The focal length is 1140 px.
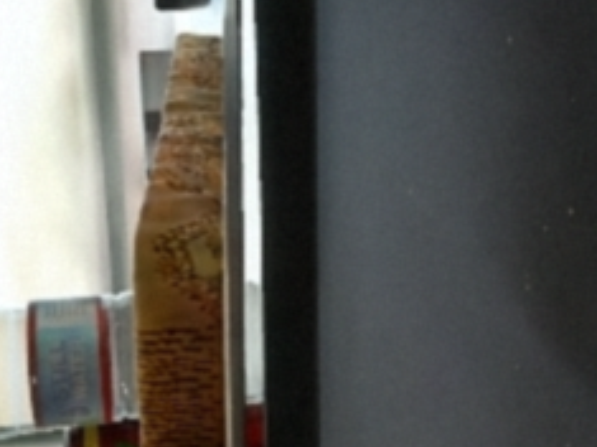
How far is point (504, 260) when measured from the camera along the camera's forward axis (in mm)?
249

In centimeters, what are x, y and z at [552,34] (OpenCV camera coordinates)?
(4.7, -3.5, 21.4)

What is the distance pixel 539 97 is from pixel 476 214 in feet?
0.166

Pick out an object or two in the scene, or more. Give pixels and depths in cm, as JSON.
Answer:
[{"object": "water bottle", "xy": [92, 384], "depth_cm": 53.0}]

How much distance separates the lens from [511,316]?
0.809ft

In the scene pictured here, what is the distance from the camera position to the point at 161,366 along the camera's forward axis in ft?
0.442

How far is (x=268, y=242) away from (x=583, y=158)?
297 millimetres

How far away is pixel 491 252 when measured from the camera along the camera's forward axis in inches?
10.15

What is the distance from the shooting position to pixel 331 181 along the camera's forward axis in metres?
0.454

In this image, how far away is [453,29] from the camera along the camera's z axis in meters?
0.276

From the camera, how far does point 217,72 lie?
0.181 meters

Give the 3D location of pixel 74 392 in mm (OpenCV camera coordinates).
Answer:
(-105, 79, 529)

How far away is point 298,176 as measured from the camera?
1.597 ft
